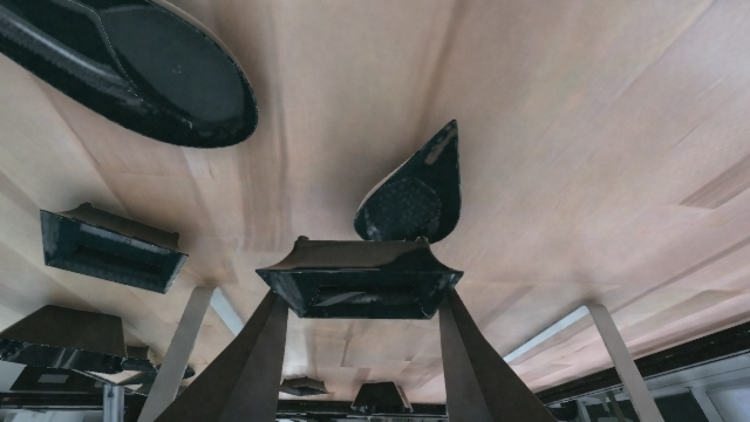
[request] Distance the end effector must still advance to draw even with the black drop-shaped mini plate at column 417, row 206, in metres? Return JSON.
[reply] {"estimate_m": 0.046}
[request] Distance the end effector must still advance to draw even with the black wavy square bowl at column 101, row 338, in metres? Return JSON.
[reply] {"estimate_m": 0.079}
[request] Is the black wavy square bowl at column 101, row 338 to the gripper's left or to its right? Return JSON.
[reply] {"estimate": "left"}
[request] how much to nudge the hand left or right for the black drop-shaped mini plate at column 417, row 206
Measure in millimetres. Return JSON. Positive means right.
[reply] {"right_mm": 26}
